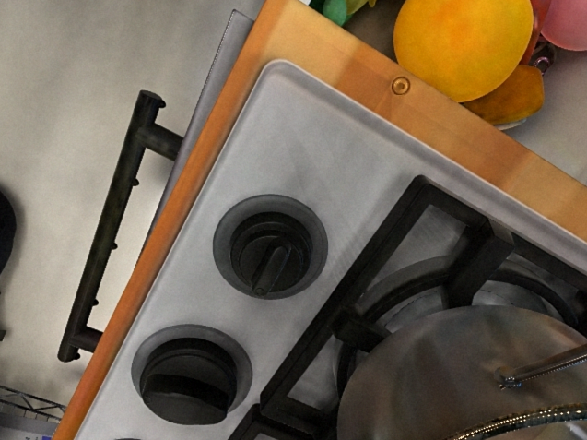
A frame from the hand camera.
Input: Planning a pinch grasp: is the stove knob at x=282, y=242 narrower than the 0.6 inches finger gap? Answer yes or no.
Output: No.
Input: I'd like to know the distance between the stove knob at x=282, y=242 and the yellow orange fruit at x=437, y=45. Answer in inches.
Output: 4.5
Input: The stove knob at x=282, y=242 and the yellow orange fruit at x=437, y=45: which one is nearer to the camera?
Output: stove knob
